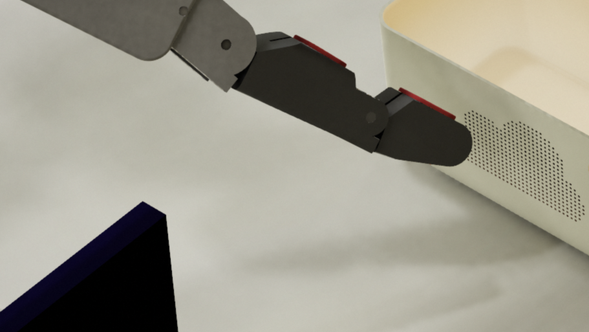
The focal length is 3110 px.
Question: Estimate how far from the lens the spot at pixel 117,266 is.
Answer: About 1.14 metres from the camera.

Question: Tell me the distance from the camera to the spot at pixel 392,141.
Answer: 1.71 metres or so.

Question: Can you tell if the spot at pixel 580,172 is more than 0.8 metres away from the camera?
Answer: yep

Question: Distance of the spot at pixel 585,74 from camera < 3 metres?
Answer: yep

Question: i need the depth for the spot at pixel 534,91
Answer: Approximately 1.89 metres.

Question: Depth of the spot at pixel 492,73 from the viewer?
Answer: 1.91 metres or so.

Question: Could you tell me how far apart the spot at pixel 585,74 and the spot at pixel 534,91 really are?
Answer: Straight line: 0.03 metres.

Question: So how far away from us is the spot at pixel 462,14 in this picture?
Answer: Somewhere near 1.88 metres.

